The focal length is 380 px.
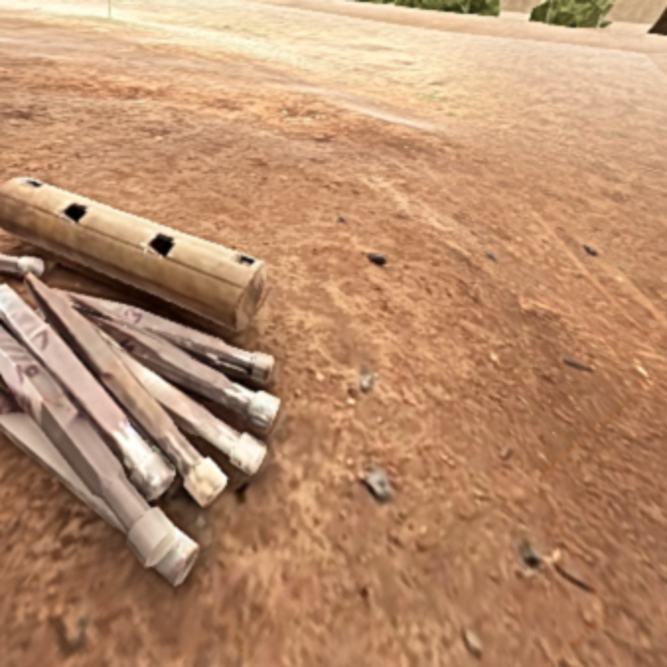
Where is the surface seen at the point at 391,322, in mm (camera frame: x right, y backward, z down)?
(41, -393, -20)

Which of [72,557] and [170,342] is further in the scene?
[170,342]

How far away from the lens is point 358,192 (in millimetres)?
604

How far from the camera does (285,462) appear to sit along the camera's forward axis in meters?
0.258

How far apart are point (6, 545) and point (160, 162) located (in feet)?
1.746

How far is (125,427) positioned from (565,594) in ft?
0.892

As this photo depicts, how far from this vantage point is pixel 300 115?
94.6cm

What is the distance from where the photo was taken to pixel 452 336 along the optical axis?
0.429 meters

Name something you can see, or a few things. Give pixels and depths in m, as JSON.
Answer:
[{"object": "tan wooden tube", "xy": [105, 247], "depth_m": 0.266}]

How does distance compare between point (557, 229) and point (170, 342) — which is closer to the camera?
point (170, 342)

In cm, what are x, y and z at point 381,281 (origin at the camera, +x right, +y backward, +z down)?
(3.7, -44.0, -6.7)

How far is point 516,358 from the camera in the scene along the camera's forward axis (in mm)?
462

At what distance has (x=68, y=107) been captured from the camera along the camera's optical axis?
0.610m

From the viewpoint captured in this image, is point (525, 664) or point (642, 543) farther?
point (642, 543)

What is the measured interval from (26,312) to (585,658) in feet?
1.260

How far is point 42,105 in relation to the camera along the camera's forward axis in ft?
1.910

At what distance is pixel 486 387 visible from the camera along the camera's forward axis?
1.314 feet

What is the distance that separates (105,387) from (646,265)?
867mm
